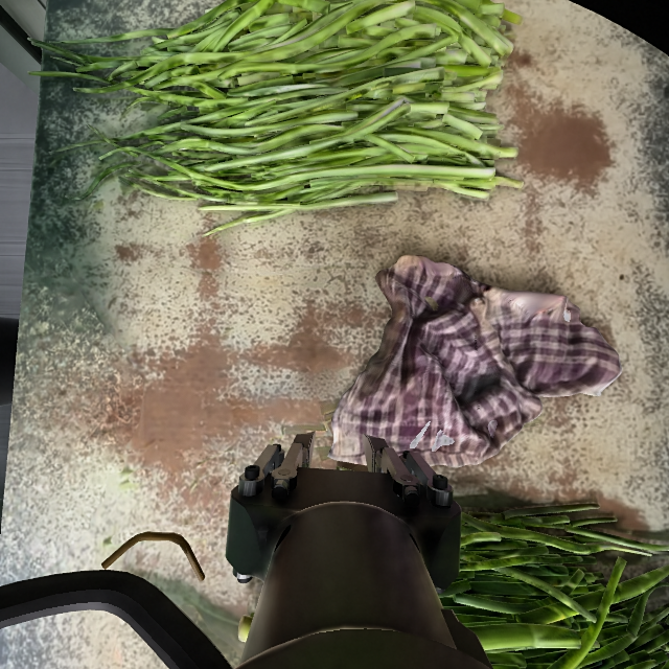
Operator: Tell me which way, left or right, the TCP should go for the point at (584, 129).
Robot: Right
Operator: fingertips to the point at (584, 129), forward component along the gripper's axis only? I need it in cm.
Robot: 1.6 centimetres
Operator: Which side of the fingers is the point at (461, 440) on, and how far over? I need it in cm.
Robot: 10.6 centimetres to the right
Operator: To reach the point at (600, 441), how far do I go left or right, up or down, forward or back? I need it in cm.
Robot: 23.2 centimetres to the right, 1.0 centimetres down, 1.4 centimetres forward
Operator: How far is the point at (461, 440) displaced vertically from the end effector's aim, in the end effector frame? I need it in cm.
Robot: 0.7 centimetres down
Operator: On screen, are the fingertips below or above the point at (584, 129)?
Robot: Below
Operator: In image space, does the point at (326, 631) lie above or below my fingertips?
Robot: Below
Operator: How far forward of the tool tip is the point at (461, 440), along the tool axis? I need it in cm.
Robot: 0.7 centimetres
